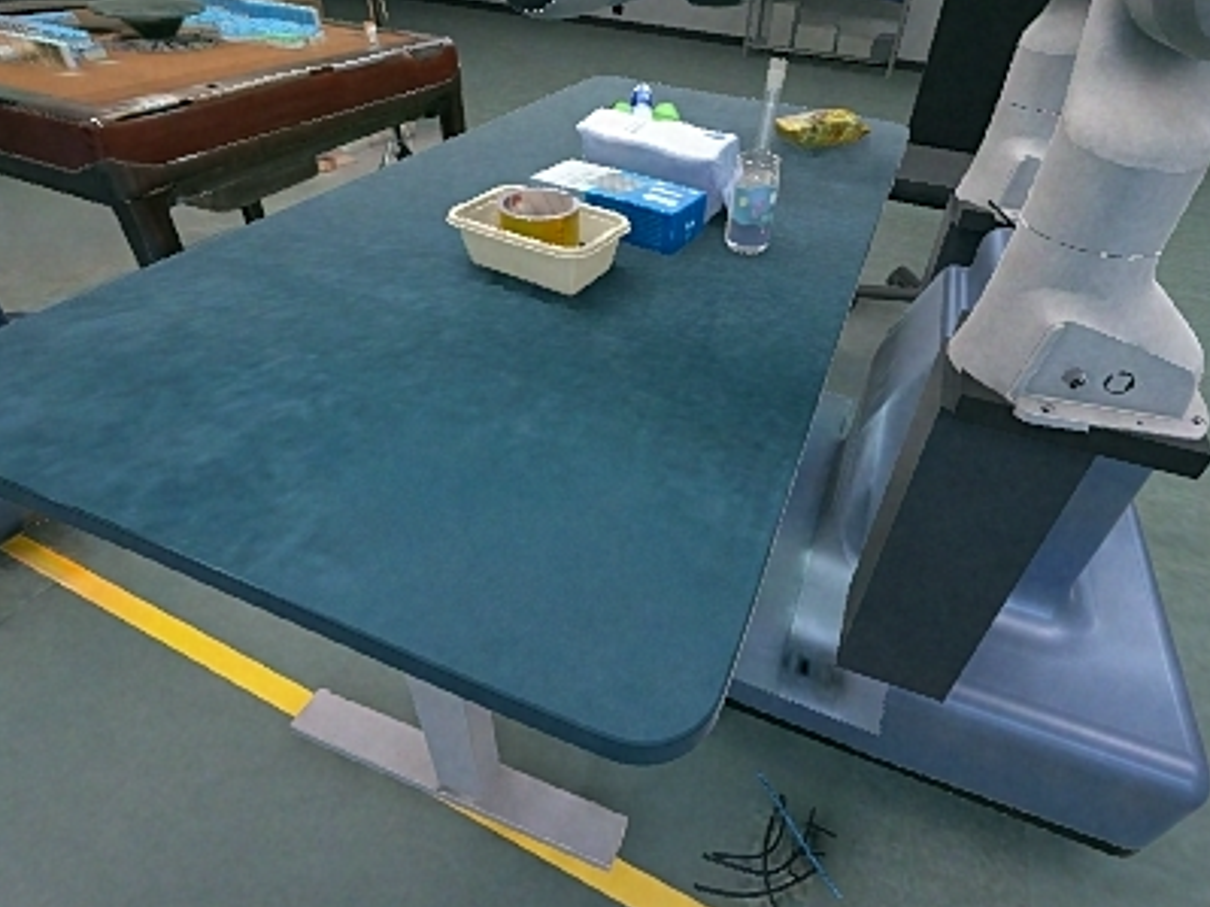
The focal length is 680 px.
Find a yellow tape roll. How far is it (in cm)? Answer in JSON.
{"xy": [547, 222], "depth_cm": 72.0}
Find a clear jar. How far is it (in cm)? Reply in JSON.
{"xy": [762, 180], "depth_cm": 80.2}
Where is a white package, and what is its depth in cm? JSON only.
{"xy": [638, 153], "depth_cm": 90.2}
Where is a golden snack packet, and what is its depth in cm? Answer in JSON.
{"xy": [823, 134], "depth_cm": 123.1}
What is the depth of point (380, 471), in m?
0.512
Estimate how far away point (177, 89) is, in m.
1.272
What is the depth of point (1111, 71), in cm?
51.0
